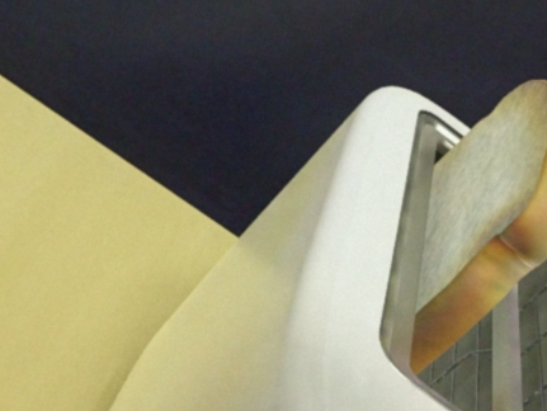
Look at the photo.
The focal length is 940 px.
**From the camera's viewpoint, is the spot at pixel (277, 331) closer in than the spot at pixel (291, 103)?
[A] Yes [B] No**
[A] Yes

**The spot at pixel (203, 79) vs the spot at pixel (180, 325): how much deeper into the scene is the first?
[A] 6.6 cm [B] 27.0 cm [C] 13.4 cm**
[B] 27.0 cm

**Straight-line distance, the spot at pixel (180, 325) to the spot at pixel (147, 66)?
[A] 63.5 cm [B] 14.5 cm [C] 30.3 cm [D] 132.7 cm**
[C] 30.3 cm

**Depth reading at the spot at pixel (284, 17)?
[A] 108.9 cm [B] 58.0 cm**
[B] 58.0 cm

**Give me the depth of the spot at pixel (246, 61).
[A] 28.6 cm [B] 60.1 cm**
[B] 60.1 cm

